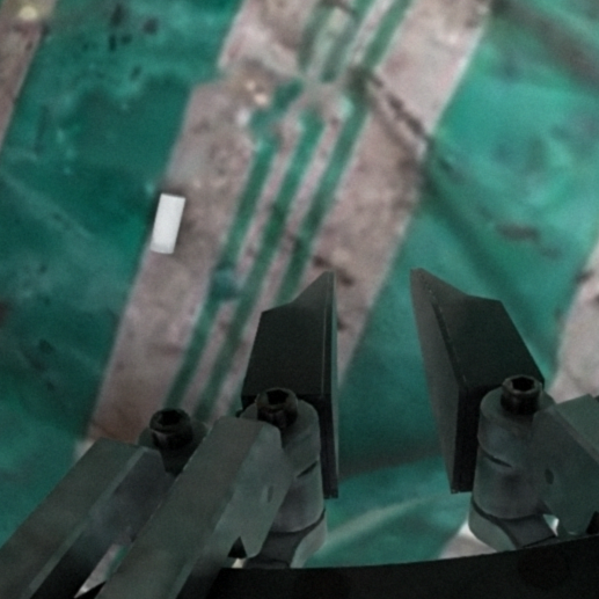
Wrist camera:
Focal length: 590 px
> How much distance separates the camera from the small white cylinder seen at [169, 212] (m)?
~0.219 m
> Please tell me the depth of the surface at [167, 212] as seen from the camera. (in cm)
~21.8 cm
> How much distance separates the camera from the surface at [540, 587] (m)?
~0.045 m
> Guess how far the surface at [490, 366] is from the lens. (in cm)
~8.3 cm
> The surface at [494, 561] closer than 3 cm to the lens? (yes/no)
no
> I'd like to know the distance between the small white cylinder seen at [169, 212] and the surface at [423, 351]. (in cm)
~13.2 cm
